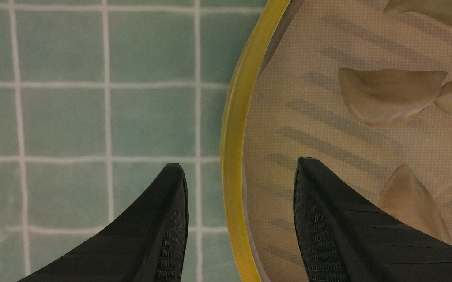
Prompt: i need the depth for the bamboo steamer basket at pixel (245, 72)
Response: 13.3 centimetres

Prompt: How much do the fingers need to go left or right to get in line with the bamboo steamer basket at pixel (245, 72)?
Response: right 0.3 centimetres

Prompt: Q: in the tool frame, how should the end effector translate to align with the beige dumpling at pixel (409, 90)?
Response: right 7.6 centimetres / up 1.2 centimetres

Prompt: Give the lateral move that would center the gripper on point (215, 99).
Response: left 0.7 centimetres

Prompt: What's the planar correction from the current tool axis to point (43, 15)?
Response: left 9.5 centimetres / up 3.5 centimetres

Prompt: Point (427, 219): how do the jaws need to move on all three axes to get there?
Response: right 8.5 centimetres / down 3.9 centimetres / forward 2.9 centimetres

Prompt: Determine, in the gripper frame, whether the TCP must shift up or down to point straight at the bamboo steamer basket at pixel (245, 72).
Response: up

